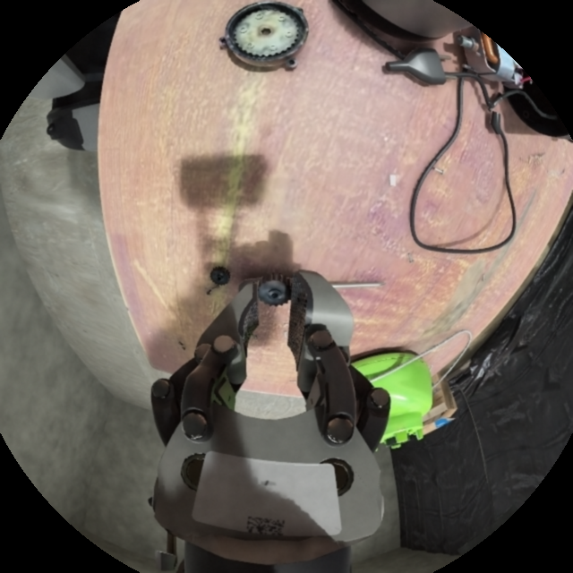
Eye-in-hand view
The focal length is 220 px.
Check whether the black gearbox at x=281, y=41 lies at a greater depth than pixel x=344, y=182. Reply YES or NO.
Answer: NO.
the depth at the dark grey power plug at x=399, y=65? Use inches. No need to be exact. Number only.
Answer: 3
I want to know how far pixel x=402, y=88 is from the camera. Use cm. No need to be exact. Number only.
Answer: 11
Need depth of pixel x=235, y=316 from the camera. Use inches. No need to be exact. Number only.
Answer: 4
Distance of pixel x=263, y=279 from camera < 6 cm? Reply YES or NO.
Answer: NO.
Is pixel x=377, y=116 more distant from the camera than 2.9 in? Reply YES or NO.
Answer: YES.
